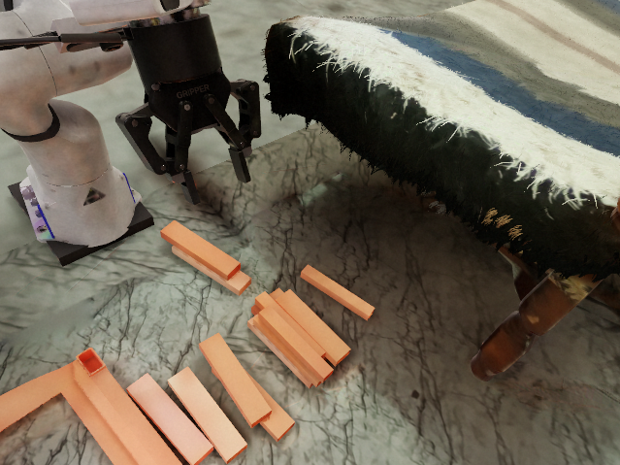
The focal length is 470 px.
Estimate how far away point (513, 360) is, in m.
0.755
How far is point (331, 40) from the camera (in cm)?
68.6
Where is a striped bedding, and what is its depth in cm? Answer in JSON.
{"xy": [500, 149], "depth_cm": 60.4}
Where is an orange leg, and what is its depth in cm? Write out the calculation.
Position in the image: (146, 390)
Opposite edges: (136, 380), (204, 458)
Apparent span = √((204 - 136)² + (458 - 380)²) = 103 px
True span ≈ 16.0 cm
Depth = focal length × true span / apparent span = 470 × 16.0 / 103 = 73.0 cm
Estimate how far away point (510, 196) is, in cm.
56.3
